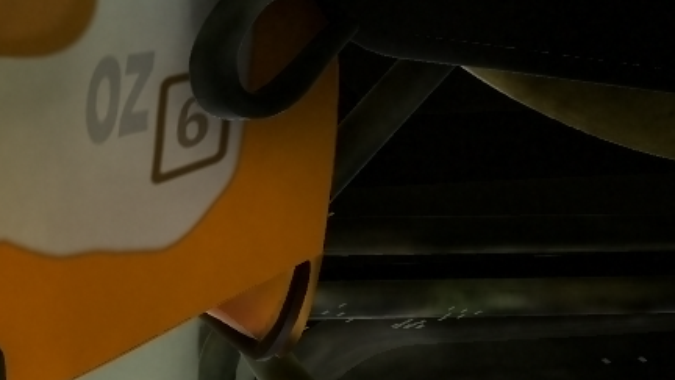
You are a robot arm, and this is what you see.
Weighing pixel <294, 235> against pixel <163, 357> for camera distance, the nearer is pixel <294, 235>.
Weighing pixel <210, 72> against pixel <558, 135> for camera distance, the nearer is pixel <210, 72>.
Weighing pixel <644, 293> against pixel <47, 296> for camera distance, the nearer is pixel <47, 296>.
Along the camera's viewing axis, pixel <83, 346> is 22 cm out.
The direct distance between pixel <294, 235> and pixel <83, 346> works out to 3 cm.
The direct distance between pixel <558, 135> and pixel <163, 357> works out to 8 cm.
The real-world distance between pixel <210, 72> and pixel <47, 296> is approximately 3 cm.
